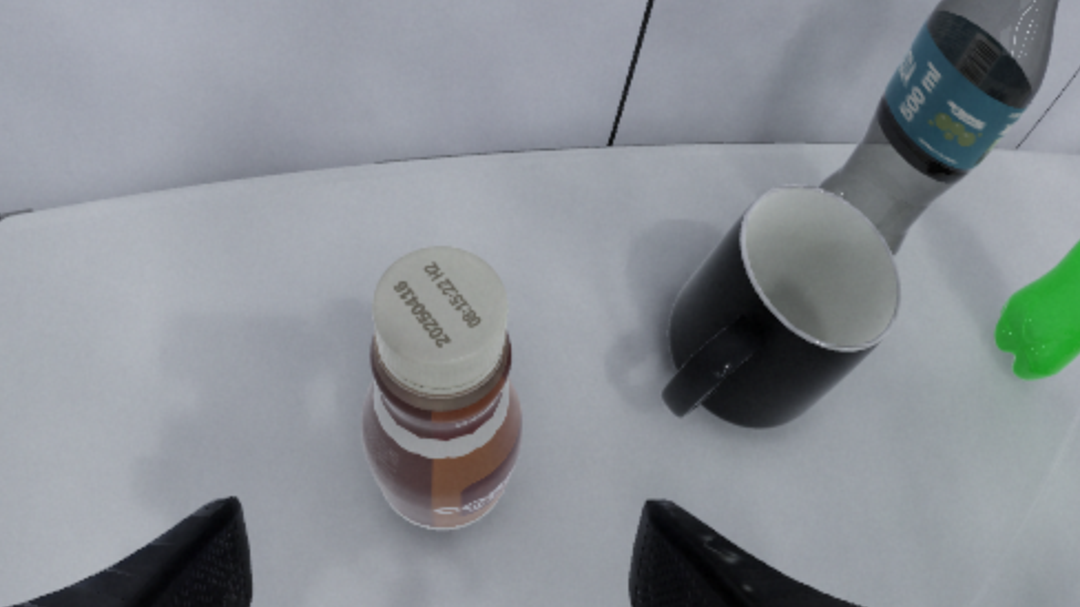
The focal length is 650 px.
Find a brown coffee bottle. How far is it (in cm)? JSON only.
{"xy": [432, 475], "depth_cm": 19.7}
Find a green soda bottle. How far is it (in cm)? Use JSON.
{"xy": [1061, 322], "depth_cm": 26.2}
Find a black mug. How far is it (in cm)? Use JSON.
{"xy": [740, 331], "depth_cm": 24.2}
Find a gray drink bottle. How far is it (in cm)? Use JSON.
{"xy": [923, 156], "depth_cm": 24.3}
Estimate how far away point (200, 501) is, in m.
0.28
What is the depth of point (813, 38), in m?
0.31
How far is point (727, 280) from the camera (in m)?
0.26
